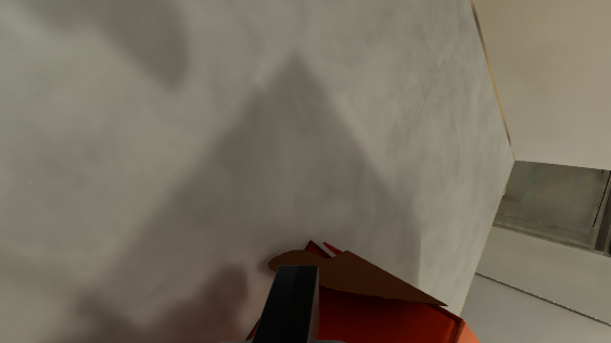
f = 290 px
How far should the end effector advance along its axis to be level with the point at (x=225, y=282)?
about 5.3cm
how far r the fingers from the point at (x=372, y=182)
about 14.5cm
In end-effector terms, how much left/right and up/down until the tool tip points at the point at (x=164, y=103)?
5.9cm left and 6.2cm up
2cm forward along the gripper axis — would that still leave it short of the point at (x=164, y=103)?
yes
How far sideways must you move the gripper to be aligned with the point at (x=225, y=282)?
4.7cm left
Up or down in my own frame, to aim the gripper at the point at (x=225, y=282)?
down
